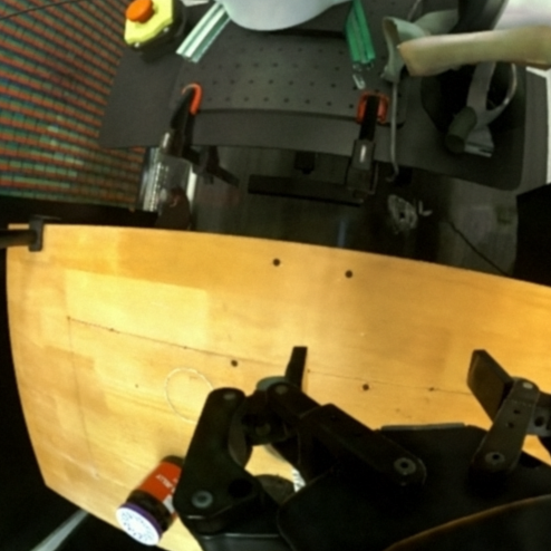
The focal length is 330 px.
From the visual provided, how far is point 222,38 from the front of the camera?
369mm

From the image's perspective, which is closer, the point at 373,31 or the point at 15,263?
the point at 373,31

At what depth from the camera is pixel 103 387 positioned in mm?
450

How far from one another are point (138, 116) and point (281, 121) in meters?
0.221

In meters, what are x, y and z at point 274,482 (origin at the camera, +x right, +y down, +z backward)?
(-0.011, 0.276, -0.380)

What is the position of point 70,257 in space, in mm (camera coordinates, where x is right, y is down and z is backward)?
(-323, -36, -448)

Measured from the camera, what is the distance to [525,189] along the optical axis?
979 millimetres

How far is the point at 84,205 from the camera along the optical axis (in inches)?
35.33

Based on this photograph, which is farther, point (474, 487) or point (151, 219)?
point (151, 219)

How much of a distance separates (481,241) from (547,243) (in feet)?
0.947

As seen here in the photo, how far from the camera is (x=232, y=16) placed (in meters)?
0.318

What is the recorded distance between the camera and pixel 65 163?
0.848 metres

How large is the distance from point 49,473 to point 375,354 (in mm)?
771

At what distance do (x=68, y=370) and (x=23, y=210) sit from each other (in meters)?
0.489

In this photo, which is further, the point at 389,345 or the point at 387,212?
the point at 387,212

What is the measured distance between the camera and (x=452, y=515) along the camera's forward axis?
53 millimetres

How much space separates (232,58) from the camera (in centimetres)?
36.7
